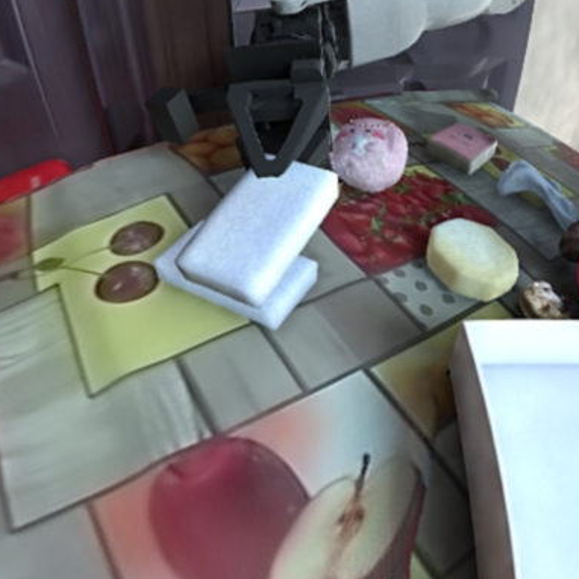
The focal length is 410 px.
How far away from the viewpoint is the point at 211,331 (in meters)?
0.23

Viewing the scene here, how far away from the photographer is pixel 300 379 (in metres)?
0.21

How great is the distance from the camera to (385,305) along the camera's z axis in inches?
9.80

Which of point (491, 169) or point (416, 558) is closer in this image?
point (416, 558)

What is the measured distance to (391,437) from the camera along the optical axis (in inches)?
7.29

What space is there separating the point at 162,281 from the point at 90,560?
0.561ft

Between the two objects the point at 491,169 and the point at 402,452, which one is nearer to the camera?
the point at 402,452

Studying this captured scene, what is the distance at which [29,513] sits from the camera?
14.6cm

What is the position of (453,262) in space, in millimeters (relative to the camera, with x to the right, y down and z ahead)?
(105, -20, 249)

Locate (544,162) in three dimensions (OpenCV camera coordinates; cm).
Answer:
(32.6, -17.8, 44.4)

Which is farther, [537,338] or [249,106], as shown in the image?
[249,106]

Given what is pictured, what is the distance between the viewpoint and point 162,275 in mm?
249

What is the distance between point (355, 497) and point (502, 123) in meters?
0.59

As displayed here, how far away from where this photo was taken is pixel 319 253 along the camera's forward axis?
0.915 feet

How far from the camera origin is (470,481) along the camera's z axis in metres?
0.16

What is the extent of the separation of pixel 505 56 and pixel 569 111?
0.79m
